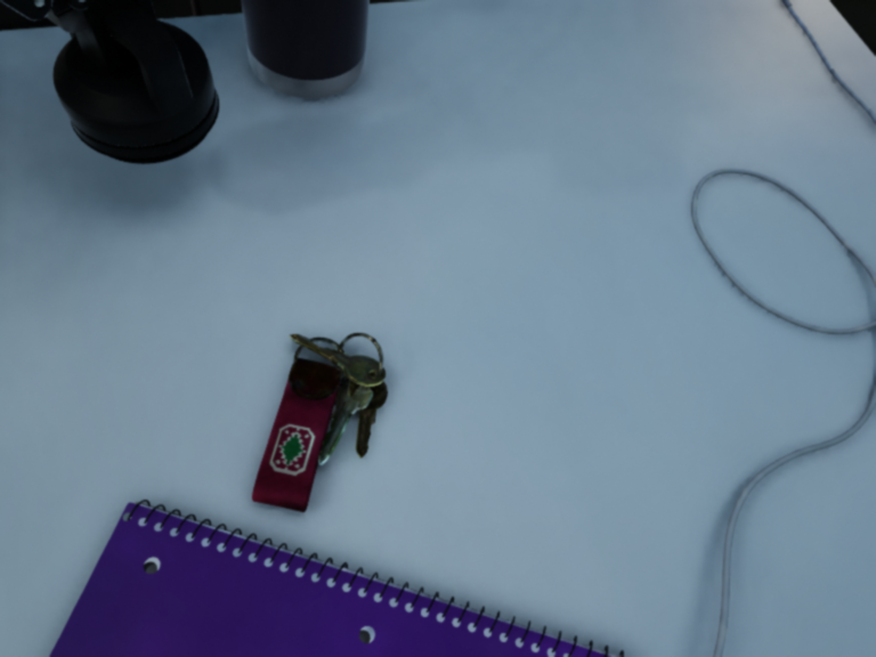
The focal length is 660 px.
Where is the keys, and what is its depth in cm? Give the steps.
Position in the image: (308, 382)
Endpoints: (304, 511), (344, 337)
Span in the image = sqrt((344 - 304)^2 + (511 - 337)^2) = 179 px
True span: about 9.9 cm
Distance = focal length * true span / span in the image = 660 * 9.9 / 179 = 36.5 cm
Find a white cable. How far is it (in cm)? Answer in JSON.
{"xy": [802, 199], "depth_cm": 49.8}
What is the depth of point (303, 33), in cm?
42.5
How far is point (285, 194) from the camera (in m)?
0.43
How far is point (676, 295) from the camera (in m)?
0.44
